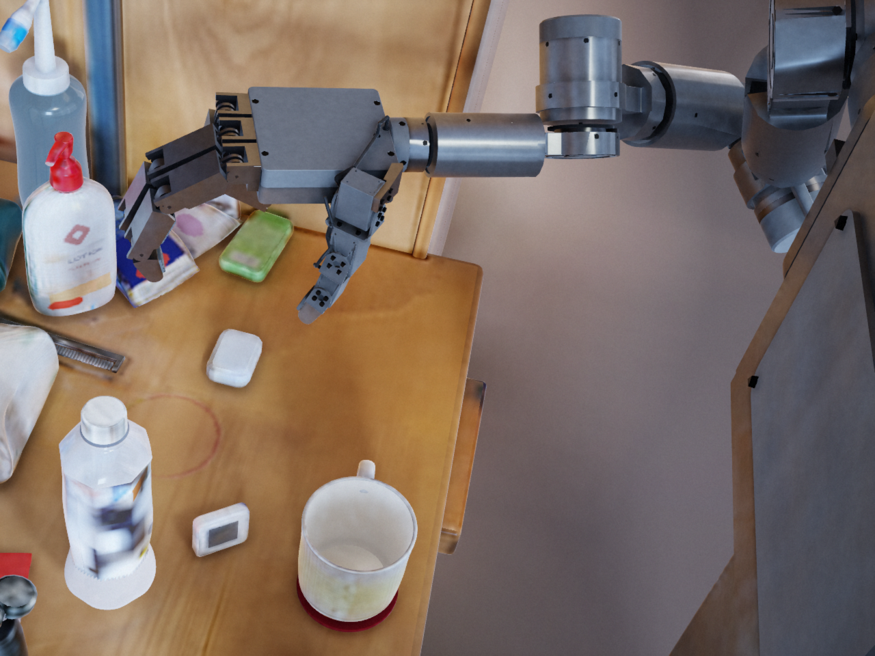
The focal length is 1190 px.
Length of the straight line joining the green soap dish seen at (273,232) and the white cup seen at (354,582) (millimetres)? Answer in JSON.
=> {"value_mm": 451}
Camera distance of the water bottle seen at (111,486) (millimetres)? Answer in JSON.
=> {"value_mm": 797}
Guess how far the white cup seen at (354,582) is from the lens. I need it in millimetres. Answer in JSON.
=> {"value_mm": 882}
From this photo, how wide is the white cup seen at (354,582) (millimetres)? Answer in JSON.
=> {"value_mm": 85}
